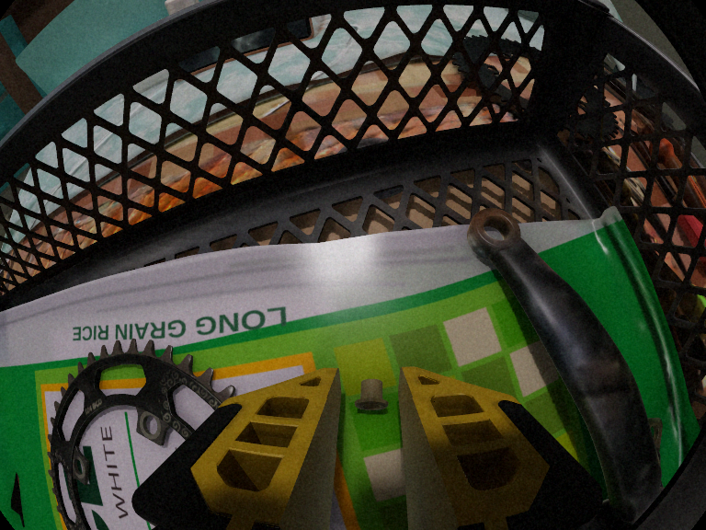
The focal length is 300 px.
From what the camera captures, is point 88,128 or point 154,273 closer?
point 88,128

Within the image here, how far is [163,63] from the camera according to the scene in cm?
7.4

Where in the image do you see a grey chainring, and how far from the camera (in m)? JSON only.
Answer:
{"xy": [153, 404], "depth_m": 0.098}

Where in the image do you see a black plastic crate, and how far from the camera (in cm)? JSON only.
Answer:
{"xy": [270, 199], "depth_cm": 14.6}

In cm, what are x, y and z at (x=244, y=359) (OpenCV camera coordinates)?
(-4.4, 3.8, 11.1)

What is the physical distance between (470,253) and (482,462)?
0.094m

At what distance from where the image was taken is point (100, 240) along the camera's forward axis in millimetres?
125

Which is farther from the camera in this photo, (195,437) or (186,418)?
(186,418)

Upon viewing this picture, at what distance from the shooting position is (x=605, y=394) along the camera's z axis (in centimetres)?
7.2

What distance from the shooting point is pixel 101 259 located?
5.45 inches

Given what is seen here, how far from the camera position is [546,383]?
97 mm

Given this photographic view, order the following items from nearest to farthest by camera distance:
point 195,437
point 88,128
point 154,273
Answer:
point 195,437
point 88,128
point 154,273

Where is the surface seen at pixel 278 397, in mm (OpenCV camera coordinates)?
(-19, 34, 69)

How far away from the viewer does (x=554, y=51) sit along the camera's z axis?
102mm

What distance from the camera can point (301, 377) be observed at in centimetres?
8.0

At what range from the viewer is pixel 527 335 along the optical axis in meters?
0.106

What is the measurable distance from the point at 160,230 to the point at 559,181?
0.764ft

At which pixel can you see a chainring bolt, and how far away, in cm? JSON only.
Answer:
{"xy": [370, 393], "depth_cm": 9.5}

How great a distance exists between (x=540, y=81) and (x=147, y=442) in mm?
267

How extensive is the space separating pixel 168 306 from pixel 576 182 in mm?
228
